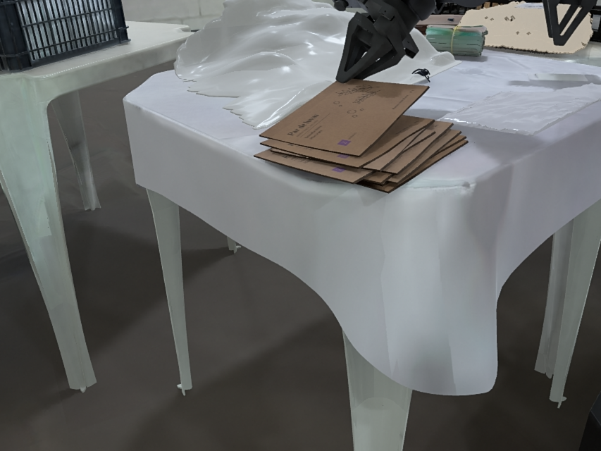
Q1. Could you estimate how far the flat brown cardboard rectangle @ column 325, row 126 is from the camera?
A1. 63.6 centimetres

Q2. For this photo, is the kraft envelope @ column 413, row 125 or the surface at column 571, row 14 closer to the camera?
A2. the kraft envelope @ column 413, row 125

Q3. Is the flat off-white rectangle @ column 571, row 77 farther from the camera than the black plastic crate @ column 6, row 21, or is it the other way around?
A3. the black plastic crate

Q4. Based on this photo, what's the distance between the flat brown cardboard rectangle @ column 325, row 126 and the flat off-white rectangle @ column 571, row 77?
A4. 49.1 centimetres

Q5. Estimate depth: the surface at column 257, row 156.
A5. 59.3 centimetres

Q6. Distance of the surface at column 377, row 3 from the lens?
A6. 68.0 centimetres

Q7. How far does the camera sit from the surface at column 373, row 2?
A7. 68.7 centimetres

